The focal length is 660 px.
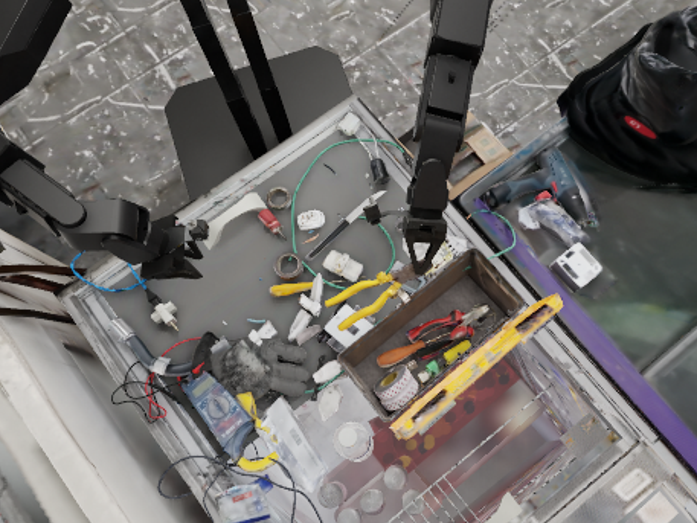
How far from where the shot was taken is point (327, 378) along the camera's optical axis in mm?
1272

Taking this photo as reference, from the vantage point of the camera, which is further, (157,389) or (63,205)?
(157,389)

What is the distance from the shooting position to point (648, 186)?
141.1 cm

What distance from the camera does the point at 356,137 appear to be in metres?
1.450

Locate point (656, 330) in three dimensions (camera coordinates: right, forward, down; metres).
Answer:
(0.638, 1.322, 0.142)

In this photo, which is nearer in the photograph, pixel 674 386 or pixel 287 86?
pixel 674 386

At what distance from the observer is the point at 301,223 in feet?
4.503

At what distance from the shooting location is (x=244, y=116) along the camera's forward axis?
1.942 metres

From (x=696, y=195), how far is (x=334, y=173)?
788 mm

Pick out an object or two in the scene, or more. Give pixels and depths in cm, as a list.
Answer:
- black cloth (667, 166): 137.0 cm
- toolbox (432, 406): 98.3 cm
- dark grey glove (258, 372): 129.2 cm
- white box (577, 269): 133.0 cm
- dark curved pipe (159, 365): 130.1 cm

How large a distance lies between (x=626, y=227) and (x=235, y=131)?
1.318m

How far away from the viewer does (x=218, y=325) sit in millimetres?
1349

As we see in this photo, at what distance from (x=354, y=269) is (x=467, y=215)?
0.275 metres

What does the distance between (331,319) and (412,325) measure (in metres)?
0.161

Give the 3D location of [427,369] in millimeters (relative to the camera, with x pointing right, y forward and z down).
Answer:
(153, 1255, 208)

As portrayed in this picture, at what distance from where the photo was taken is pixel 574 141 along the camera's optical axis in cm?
146.4

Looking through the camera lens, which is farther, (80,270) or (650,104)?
(80,270)

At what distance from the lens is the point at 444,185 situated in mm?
1073
